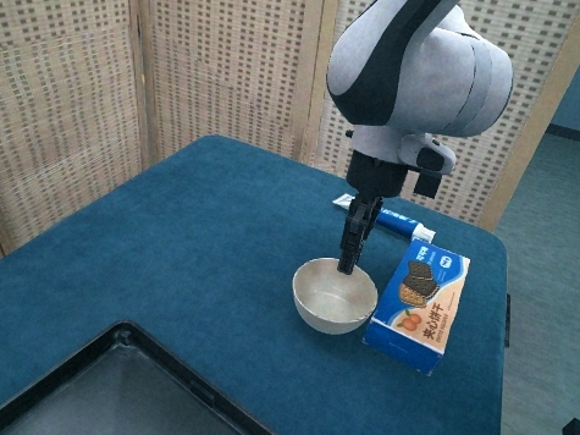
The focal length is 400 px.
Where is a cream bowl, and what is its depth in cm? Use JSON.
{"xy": [338, 296], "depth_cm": 60.6}
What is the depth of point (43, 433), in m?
0.416
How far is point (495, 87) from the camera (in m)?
0.367
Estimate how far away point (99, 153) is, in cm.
107.6
